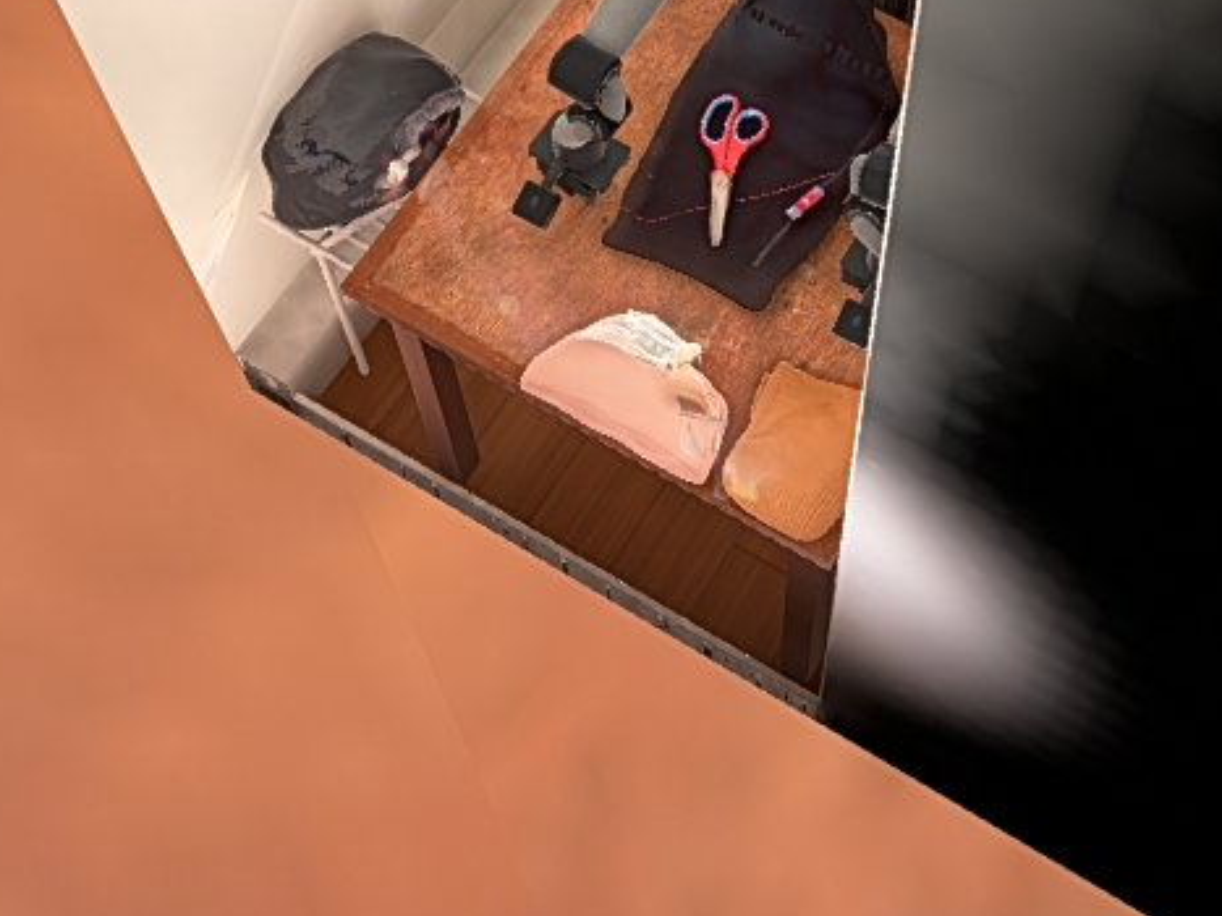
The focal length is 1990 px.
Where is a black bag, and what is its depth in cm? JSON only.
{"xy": [344, 95], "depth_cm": 245.8}
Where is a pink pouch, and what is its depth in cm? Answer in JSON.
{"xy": [668, 404], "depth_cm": 211.6}
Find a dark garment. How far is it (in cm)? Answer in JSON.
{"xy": [804, 61], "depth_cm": 242.2}
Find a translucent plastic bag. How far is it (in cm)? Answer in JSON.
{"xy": [621, 331], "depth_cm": 215.1}
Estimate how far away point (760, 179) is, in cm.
233.8
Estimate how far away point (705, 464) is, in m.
2.127
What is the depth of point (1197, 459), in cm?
148.5
